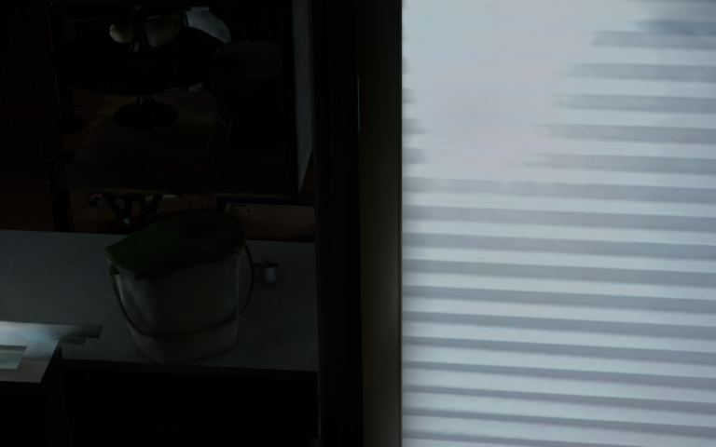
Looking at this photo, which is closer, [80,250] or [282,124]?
[282,124]

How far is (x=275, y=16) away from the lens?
4257mm

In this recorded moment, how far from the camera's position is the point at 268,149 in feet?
9.687

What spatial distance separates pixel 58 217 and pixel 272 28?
28.48 inches

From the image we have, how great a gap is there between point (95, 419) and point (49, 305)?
40.4 cm

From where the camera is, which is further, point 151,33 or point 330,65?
point 151,33

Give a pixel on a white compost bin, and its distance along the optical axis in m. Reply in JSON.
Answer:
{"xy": [175, 265], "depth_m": 3.199}

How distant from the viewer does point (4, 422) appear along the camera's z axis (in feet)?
10.740

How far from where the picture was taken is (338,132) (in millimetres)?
2695

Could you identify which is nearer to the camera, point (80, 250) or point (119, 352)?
point (119, 352)

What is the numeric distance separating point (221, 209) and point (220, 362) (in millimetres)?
754

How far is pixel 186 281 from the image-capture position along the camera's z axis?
3.227 metres

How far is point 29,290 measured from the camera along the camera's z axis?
3.566 m

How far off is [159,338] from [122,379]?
0.149 m

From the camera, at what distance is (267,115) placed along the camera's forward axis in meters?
2.916

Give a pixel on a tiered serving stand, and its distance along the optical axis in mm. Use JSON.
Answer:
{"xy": [188, 60], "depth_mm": 3022}

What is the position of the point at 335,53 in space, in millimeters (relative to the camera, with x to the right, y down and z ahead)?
(-36, -265, 2624)

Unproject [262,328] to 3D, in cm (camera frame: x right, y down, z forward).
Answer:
(-19.5, 21.4, 343.1)

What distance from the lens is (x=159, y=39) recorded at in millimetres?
3059
